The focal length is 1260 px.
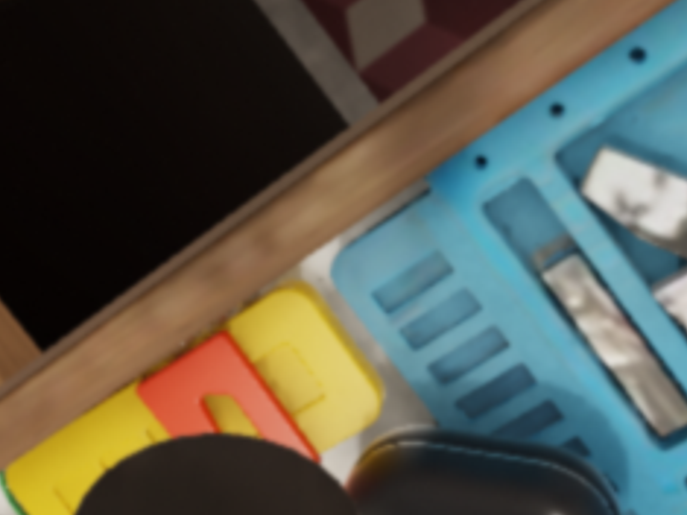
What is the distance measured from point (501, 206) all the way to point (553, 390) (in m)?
0.037

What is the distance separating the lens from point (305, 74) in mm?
975

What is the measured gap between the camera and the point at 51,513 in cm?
26.9

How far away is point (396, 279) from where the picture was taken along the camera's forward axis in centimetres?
24.4

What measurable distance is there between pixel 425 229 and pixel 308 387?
0.040m

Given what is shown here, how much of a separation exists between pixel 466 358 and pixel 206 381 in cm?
5.1

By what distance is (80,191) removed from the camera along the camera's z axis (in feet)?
1.803

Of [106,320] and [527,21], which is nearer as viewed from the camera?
[527,21]

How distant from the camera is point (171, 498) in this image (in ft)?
0.241

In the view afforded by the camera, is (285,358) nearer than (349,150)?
No

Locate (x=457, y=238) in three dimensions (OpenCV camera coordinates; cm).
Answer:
(2.1, -0.3, 23.7)

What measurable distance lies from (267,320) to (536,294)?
51mm

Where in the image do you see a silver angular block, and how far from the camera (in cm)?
[673,200], 22.7 cm

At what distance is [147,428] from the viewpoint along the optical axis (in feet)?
0.849

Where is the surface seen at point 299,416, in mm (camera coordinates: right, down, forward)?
(-9, 32, 252)

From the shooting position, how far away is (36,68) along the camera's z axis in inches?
22.99

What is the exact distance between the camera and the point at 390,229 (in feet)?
0.783

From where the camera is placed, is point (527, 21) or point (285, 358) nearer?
point (527, 21)
